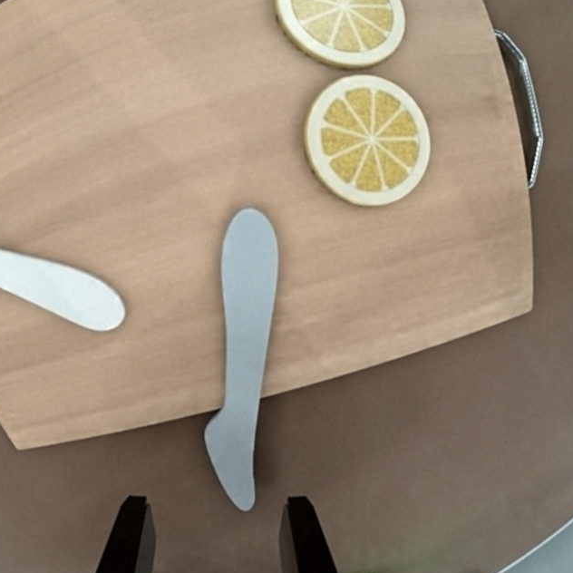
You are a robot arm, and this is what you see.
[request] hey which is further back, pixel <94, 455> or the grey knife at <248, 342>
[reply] Pixel <94, 455>.
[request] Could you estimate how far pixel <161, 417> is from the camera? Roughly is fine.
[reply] 19cm.
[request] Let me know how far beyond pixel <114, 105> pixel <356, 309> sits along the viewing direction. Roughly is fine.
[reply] 4cm.
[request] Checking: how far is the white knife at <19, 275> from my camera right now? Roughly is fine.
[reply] 15cm.
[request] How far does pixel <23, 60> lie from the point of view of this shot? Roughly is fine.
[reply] 13cm.
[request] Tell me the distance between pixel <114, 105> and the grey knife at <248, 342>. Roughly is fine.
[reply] 12cm.
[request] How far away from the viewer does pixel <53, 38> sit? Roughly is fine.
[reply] 13cm.
